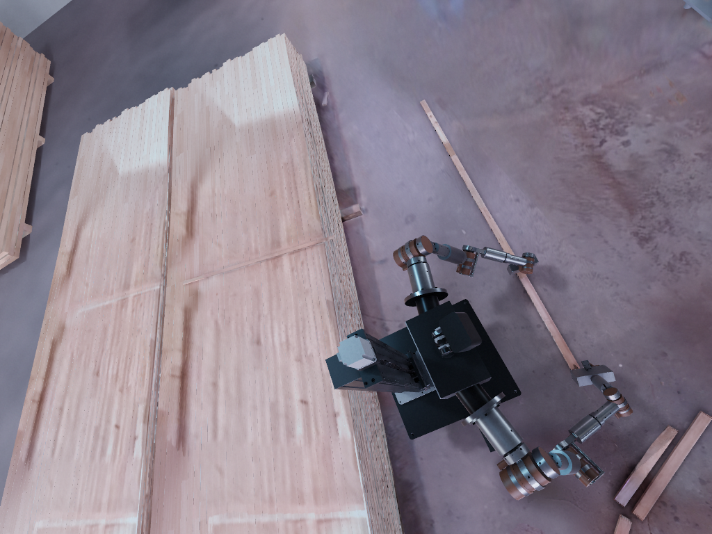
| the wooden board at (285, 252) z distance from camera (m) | 2.01 |
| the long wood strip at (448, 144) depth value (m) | 2.37 |
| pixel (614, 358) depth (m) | 1.62 |
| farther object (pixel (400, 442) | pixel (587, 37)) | pixel (587, 37) |
